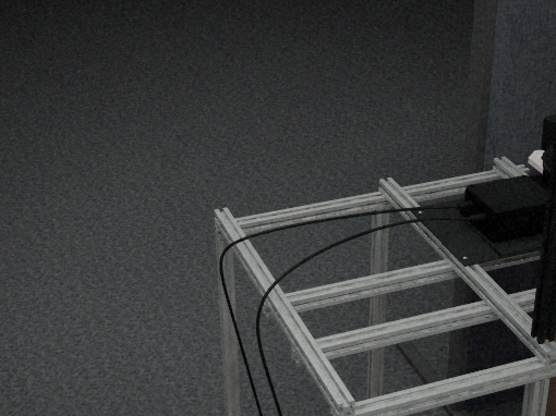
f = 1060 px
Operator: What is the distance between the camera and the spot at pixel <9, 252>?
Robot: about 267cm
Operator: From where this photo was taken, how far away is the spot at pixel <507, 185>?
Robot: about 144cm
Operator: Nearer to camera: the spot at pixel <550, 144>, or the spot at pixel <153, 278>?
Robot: the spot at pixel <550, 144>
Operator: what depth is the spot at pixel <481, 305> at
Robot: about 132cm
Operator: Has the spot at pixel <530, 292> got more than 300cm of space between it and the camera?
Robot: no
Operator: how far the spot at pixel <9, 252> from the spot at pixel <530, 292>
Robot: about 166cm
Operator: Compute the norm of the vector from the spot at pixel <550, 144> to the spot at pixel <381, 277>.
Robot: about 31cm
